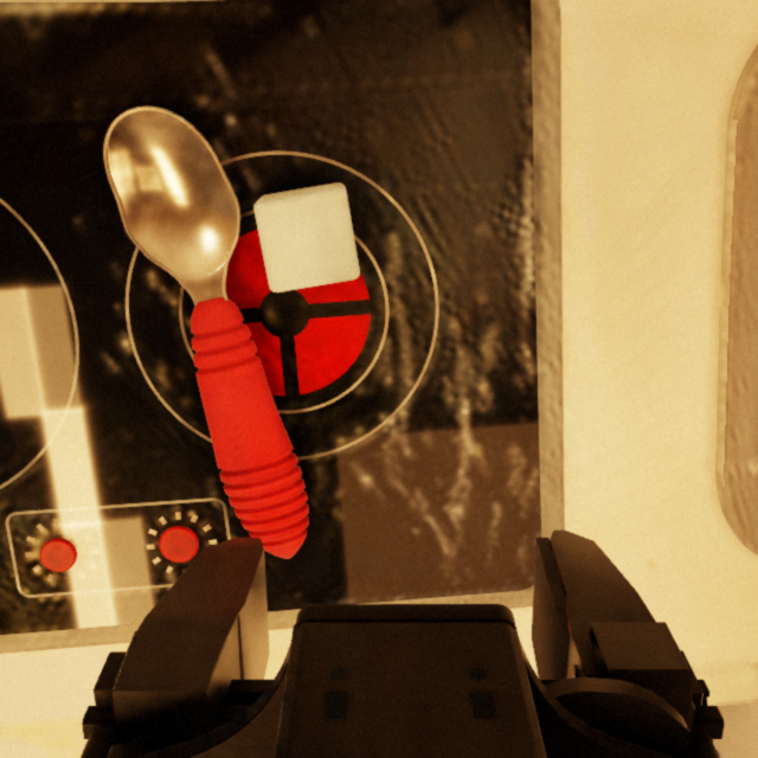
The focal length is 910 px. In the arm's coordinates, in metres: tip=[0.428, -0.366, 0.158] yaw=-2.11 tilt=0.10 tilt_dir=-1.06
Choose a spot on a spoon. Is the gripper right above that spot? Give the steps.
Spoon: at (159, 211)
Going straight down, the gripper lands at: (374, 430)
Error right in the picture ≈ -0.059 m
Error up in the picture ≈ 0.066 m
Picture right, in the arm's axes = (cos(yaw), sin(yaw)) = (cos(-2.11), sin(-2.11)) = (-0.513, -0.858)
Picture up, in the arm's axes = (-sin(yaw), cos(yaw)) = (0.858, -0.513)
Move = error right * picture right + error up * picture up = -0.059 * (-0.513, -0.858) + 0.066 * (0.858, -0.513) = (0.087, 0.017) m
Goal = tip + move = (0.428, -0.366) + (0.087, 0.017) = (0.515, -0.349) m
Distance to move = sqrt(0.087^2 + 0.017^2) = 0.089 m
Lined up (within 0.02 m)? 0.089 >= 0.02, so no
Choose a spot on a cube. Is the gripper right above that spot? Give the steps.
Cube: at (297, 218)
Going straight down, the gripper lands at: (374, 430)
Error right in the picture ≈ -0.021 m
Error up in the picture ≈ 0.066 m
Picture right, in the arm's axes = (cos(yaw), sin(yaw)) = (cos(-2.11), sin(-2.11)) = (-0.513, -0.858)
Picture up, in the arm's axes = (-sin(yaw), cos(yaw)) = (0.858, -0.513)
Move = error right * picture right + error up * picture up = -0.021 * (-0.513, -0.858) + 0.066 * (0.858, -0.513) = (0.067, -0.016) m
Goal = tip + move = (0.428, -0.366) + (0.067, -0.016) = (0.495, -0.382) m
Distance to move = sqrt(0.067^2 + (-0.016)^2) = 0.069 m
Lined up (within 0.02 m)? 0.069 >= 0.02, so no
